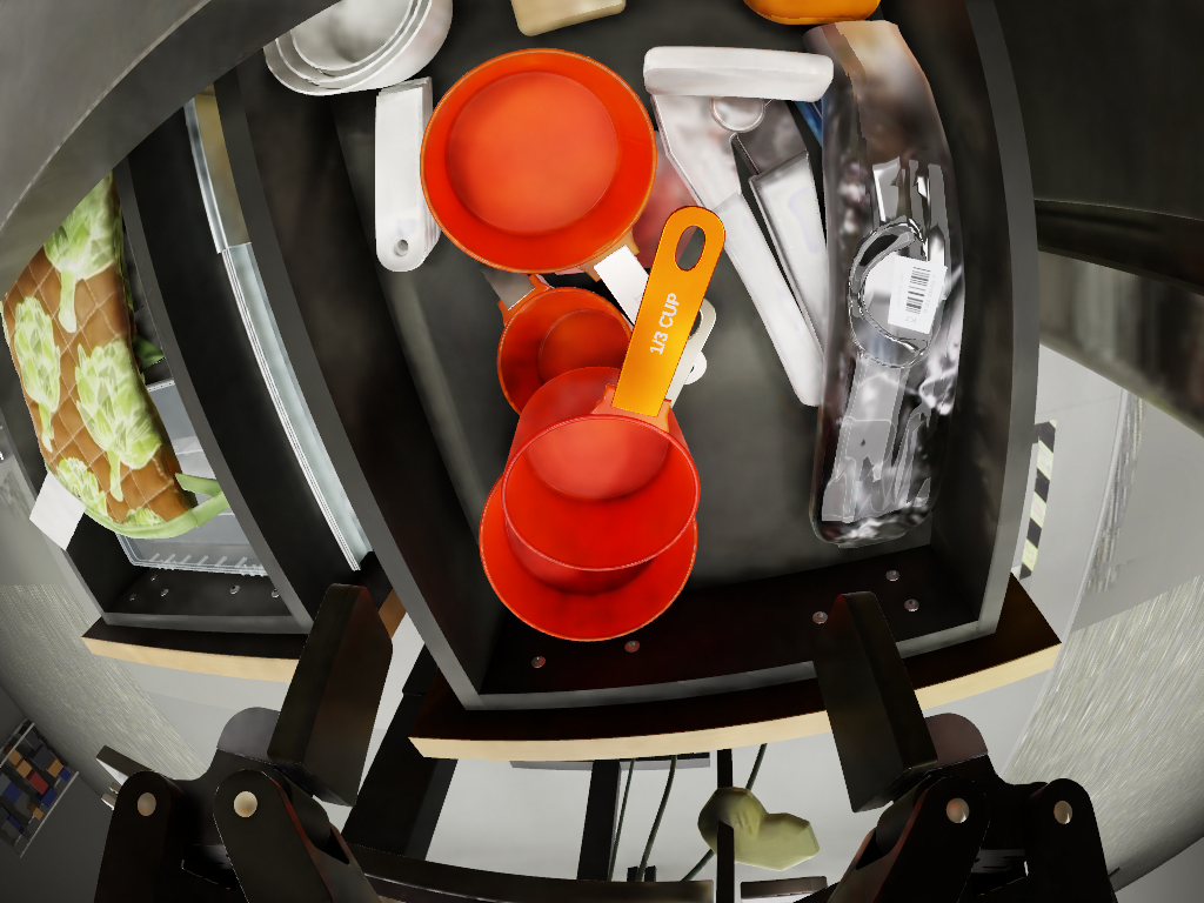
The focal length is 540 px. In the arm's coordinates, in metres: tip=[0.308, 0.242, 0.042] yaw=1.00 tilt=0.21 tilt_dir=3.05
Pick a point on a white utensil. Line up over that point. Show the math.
White utensil: at (736, 81)
Where the gripper would land: (630, 402)
Gap right in the image ≈ 0.034 m
Gap up in the image ≈ 0.115 m
Image right, in the arm's axes = (cos(yaw), sin(yaw)) = (cos(1.00), sin(1.00)) = (0.540, 0.841)
Image up, in the arm's axes = (-sin(yaw), cos(yaw)) = (-0.841, 0.540)
Move = gap right × image right + gap up × image up = 0.034 × (0.540, 0.841) + 0.115 × (-0.841, 0.540) = (-0.078, 0.091) m
Target = tip + move = (0.308, 0.242) + (-0.078, 0.091) = (0.230, 0.333) m
Length of the move = √((-0.078)² + 0.091²) = 0.120 m
Lined up to begin with (within 0.02 m)? 0.120 ≥ 0.02, so no
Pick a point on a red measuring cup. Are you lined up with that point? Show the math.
Red measuring cup: at (584, 472)
Where the gripper would land: (630, 402)
Gap right in the image ≈ -0.017 m
Gap up in the image ≈ -0.030 m
Image right, in the arm's axes = (cos(yaw), sin(yaw)) = (cos(1.00), sin(1.00)) = (0.540, 0.841)
Image up, in the arm's axes = (-sin(yaw), cos(yaw)) = (-0.841, 0.540)
Move = gap right × image right + gap up × image up = -0.017 × (0.540, 0.841) + (-0.030) × (-0.841, 0.540) = (0.016, -0.030) m
Target = tip + move = (0.308, 0.242) + (0.016, -0.030) = (0.324, 0.212) m
Length of the move = √(0.016² + (-0.030)²) = 0.034 m
Lined up (within 0.02 m)? 0.034 ≥ 0.02, so no
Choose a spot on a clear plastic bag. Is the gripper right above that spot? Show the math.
Clear plastic bag: at (878, 162)
Where the gripper would land: (630, 402)
Gap right in the image ≈ 0.086 m
Gap up in the image ≈ 0.092 m
Image right, in the arm's axes = (cos(yaw), sin(yaw)) = (cos(1.00), sin(1.00)) = (0.540, 0.841)
Image up, in the arm's axes = (-sin(yaw), cos(yaw)) = (-0.841, 0.540)
Move = gap right × image right + gap up × image up = 0.086 × (0.540, 0.841) + 0.092 × (-0.841, 0.540) = (-0.031, 0.122) m
Target = tip + move = (0.308, 0.242) + (-0.031, 0.122) = (0.277, 0.364) m
Length of the move = √((-0.031)² + 0.122²) = 0.126 m
Lined up (within 0.02 m)? 0.126 ≥ 0.02, so no
